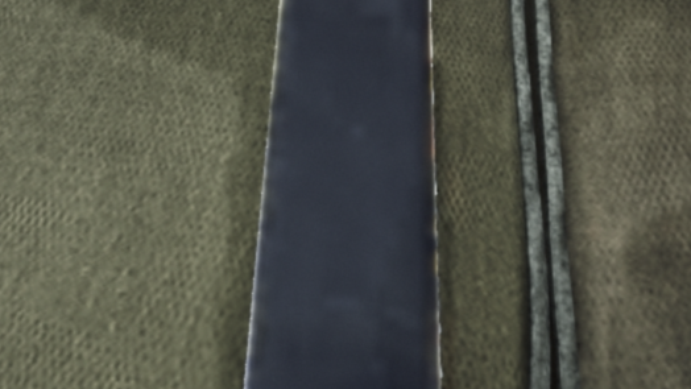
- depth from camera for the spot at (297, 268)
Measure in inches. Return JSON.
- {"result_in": 6.1}
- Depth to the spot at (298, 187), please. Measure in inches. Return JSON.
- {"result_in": 6.4}
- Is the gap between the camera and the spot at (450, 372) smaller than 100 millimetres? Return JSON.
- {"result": false}
